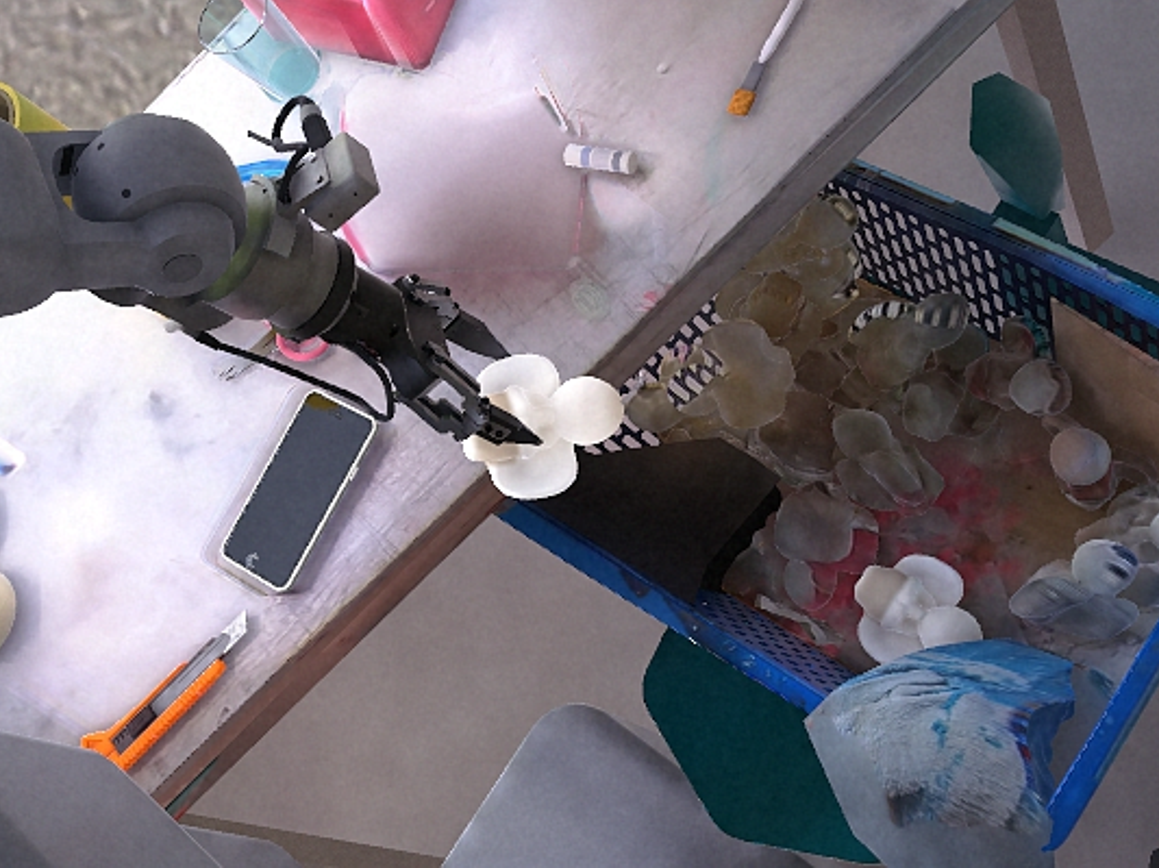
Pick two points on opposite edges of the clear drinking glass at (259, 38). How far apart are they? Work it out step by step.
Physical span ≈ 11.7 cm
Opposite edges: (206, 3), (319, 78)
Span in pixels = √((319 - 206)² + (78 - 3)²) = 136 px
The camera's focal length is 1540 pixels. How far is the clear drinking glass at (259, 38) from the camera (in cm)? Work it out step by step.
Depth = focal length · physical span / span in pixels = 1540 · 11.7 / 136 = 132.5 cm
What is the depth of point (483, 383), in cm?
107.3
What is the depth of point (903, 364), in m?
1.343
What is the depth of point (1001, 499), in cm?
132.9
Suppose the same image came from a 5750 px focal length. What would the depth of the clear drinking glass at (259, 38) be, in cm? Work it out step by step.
Depth = focal length · physical span / span in pixels = 5750 · 11.7 / 136 = 494.7 cm
